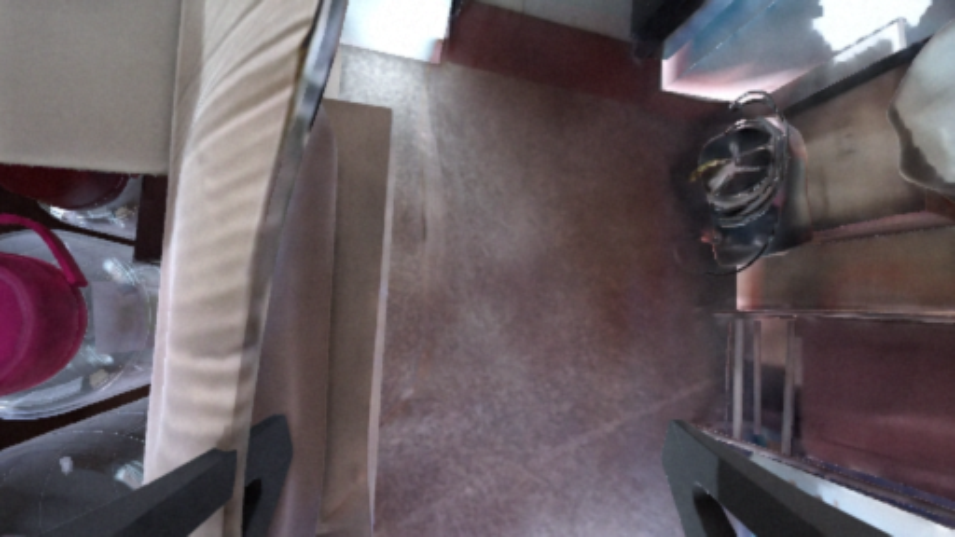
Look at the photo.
Query: Verify: TCP axis passes within 4 cm of point (314, 58). (yes/no)
Result: No
Query: Verify: TCP axis passes within 4 cm of point (245, 181). (yes/no)
Result: No
Query: need to line the fingers up with point (0, 161), which way, left or right?
Result: Left
Query: Tell me how much farther the gripper must advance to line up with point (245, 181).
Result: 1.3 cm
Query: What's the remaining forward stroke to point (314, 58)?
Result: 2.7 cm
